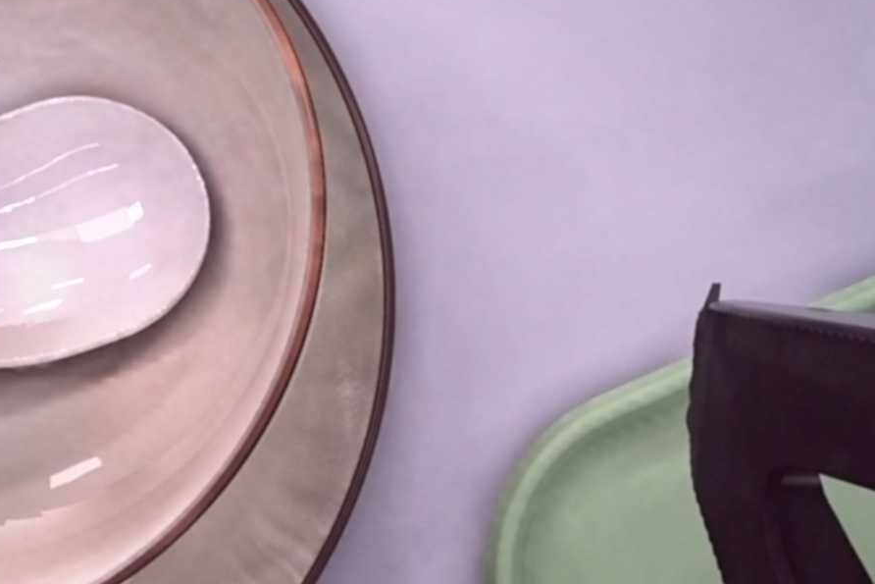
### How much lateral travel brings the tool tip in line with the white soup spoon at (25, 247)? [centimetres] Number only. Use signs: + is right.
-5.4

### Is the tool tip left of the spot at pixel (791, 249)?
yes

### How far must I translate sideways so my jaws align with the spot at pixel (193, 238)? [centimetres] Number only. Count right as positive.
-2.4

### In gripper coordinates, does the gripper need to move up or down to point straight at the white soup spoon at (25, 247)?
down

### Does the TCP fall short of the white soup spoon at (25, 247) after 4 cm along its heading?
yes

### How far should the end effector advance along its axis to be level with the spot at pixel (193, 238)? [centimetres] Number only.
9.2

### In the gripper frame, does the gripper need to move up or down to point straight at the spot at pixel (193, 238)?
down

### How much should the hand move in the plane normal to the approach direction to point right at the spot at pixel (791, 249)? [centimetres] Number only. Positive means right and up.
8.9, -3.0

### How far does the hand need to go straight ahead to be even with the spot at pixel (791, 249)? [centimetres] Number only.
11.3

